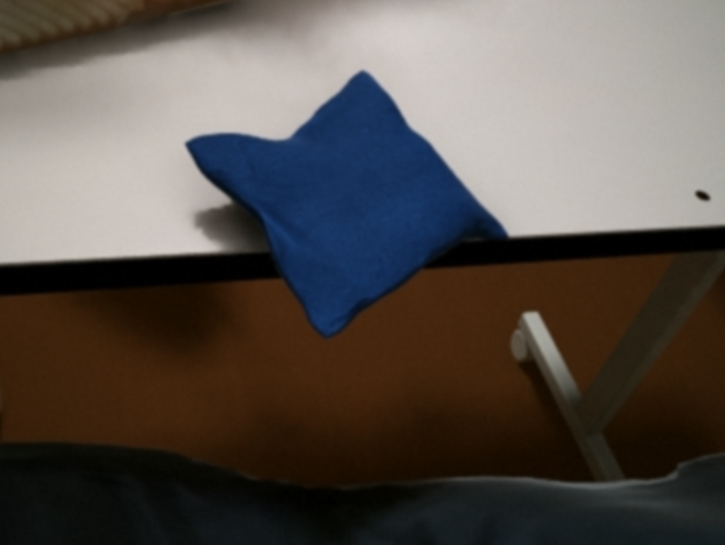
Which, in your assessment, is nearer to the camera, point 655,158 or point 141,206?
point 141,206

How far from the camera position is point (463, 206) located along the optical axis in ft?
0.937

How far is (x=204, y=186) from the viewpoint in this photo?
0.994ft

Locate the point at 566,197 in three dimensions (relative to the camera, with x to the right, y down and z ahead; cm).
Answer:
(8.9, -3.2, 34.0)

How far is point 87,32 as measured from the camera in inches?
14.26

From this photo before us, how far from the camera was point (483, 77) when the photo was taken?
400 millimetres

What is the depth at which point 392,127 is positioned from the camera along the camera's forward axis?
30.1 centimetres

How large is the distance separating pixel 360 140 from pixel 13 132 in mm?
139

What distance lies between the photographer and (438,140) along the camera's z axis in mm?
354

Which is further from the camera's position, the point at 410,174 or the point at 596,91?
the point at 596,91

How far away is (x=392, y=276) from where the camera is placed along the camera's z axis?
0.864 ft

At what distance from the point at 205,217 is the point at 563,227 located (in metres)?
0.148

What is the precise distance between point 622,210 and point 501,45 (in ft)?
0.449

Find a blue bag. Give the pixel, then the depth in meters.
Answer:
(322,232), 0.267 meters

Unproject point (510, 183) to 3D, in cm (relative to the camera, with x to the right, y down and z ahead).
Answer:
(6.5, -3.9, 34.0)

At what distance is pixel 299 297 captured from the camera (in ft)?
0.853

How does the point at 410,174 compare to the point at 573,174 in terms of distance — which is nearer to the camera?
the point at 410,174

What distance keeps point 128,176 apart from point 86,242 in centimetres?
4.0
